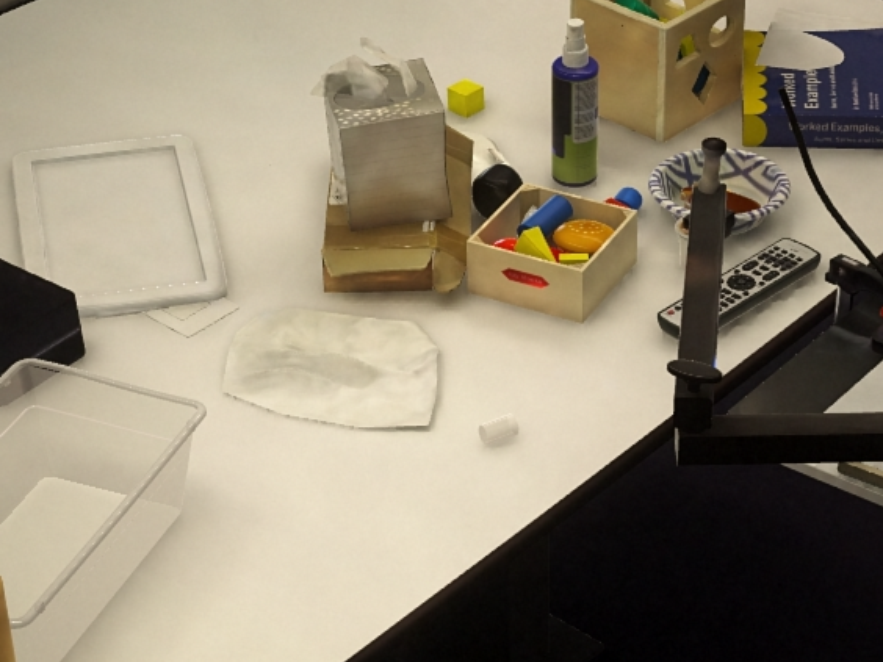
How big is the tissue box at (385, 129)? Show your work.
Physical span ≈ 19.4 cm
Opposite edges: (360, 38), (411, 222)
Span in pixels = sqrt((411 - 360)^2 + (222 - 38)^2) = 191 px
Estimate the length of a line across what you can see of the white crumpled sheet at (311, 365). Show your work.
Physical span ≈ 21.2 cm
Opposite edges: (228, 356), (436, 379)
Span in pixels = sqrt((436 - 228)^2 + (379 - 356)^2) = 209 px
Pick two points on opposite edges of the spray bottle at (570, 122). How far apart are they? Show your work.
Physical span ≈ 5.0 cm
Opposite edges: (551, 122), (597, 122)
Span in pixels = 597 - 551 = 46 px
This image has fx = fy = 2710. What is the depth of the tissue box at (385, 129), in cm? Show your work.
Distance from the camera = focal length * physical span / span in pixels = 2710 * 19.4 / 191 = 275.3 cm
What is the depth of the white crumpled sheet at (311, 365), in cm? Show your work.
Distance from the camera = focal length * physical span / span in pixels = 2710 * 21.2 / 209 = 274.9 cm
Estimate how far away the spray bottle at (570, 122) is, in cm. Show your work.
Distance from the camera = focal length * physical span / span in pixels = 2710 * 5.0 / 46 = 294.6 cm
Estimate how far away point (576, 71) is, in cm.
287.7
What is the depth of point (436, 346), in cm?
270.5
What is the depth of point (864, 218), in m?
2.904
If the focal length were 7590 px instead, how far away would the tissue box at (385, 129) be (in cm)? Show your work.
Distance from the camera = focal length * physical span / span in pixels = 7590 * 19.4 / 191 = 770.9 cm
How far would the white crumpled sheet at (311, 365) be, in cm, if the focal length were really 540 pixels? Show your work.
Distance from the camera = focal length * physical span / span in pixels = 540 * 21.2 / 209 = 54.8 cm
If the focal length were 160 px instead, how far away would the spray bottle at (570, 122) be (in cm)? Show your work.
Distance from the camera = focal length * physical span / span in pixels = 160 * 5.0 / 46 = 17.4 cm
